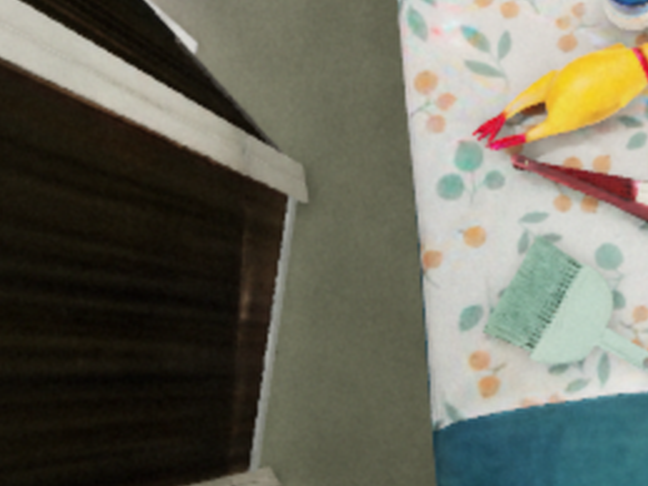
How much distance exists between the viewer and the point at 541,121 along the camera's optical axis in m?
1.426

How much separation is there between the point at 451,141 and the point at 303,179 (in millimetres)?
811

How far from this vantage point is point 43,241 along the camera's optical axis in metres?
1.336

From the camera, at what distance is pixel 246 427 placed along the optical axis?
207.8 centimetres

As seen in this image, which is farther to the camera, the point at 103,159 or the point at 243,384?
the point at 243,384

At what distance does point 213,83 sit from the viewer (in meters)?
2.202

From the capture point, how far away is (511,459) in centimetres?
140.3

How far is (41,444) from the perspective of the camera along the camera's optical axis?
1394 millimetres

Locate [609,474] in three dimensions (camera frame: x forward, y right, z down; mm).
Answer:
(1377, 305, 248)

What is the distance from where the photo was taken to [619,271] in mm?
1392

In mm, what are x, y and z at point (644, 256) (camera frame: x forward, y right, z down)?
(1386, 347, 15)

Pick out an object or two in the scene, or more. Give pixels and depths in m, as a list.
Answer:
- yellow rubber chicken (591, 81): 1.344 m
- light green small brush (589, 309): 1.385 m

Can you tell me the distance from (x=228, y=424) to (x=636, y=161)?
2.803 ft

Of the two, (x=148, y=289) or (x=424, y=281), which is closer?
(x=424, y=281)

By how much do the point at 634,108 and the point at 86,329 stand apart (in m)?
0.656

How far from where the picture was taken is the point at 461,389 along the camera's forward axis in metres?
1.422

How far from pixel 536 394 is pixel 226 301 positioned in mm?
639
